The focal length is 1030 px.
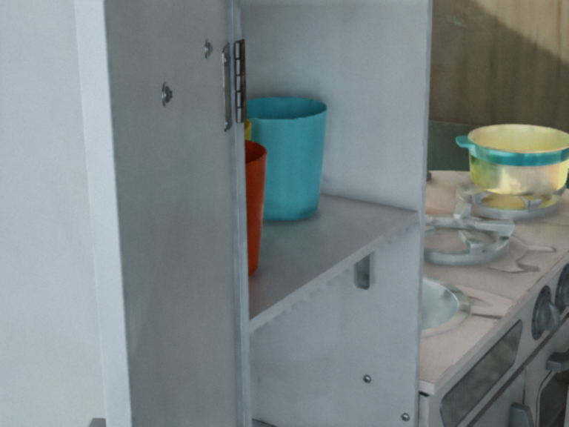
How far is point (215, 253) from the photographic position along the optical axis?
0.53m

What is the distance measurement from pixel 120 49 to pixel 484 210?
0.97 m

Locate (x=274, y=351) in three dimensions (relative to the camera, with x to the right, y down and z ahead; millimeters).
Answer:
(-9, 126, 938)

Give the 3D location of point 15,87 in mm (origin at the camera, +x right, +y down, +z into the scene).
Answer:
(-174, -82, 664)

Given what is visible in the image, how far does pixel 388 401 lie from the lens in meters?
0.88

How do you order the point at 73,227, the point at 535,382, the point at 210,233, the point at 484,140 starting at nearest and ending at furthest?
the point at 210,233
the point at 73,227
the point at 535,382
the point at 484,140

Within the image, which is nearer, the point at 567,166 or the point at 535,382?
the point at 535,382

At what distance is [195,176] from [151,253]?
96 mm

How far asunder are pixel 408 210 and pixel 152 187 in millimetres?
458

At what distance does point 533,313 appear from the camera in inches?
42.55

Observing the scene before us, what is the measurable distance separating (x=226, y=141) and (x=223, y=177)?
0.070 ft

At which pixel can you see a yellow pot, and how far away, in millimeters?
(545, 153), 1213 millimeters

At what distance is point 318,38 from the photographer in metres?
0.82

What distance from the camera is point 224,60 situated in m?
0.54

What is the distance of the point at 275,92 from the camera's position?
0.85 m

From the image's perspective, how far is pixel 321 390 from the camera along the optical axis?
3.019 feet

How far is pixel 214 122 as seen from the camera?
0.52 meters

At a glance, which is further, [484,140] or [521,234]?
[484,140]
